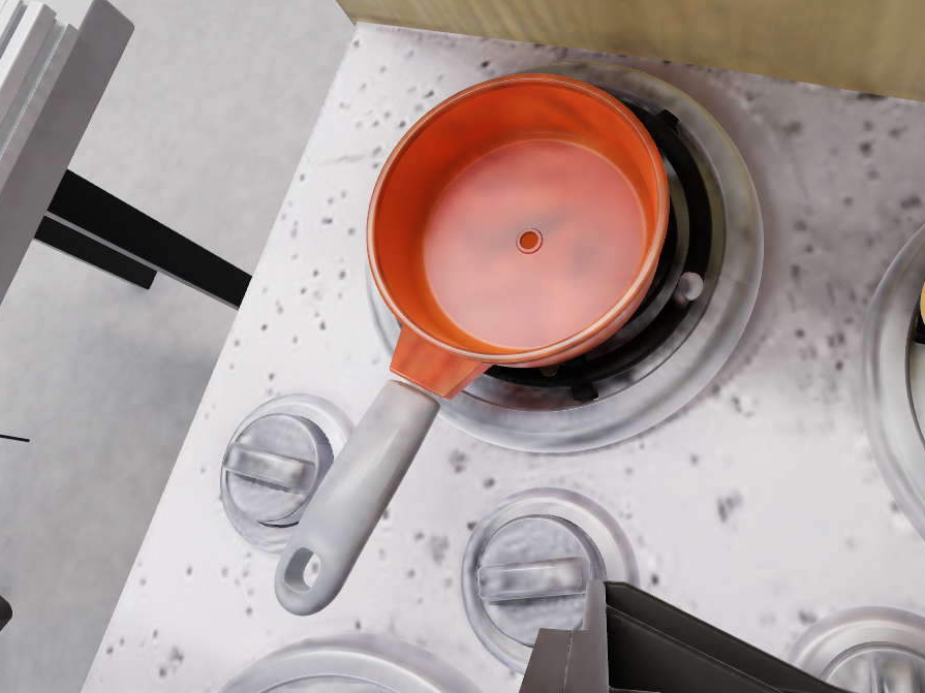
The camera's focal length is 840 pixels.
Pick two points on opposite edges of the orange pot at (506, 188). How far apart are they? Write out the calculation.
Physical span: about 8.9 cm
Edge pixels: (368, 259), (669, 200)
Span in pixels = sqrt((669 - 368)^2 + (259 - 200)^2) = 307 px
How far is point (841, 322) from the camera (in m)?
0.249
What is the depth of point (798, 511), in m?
0.237
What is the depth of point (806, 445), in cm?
24.2
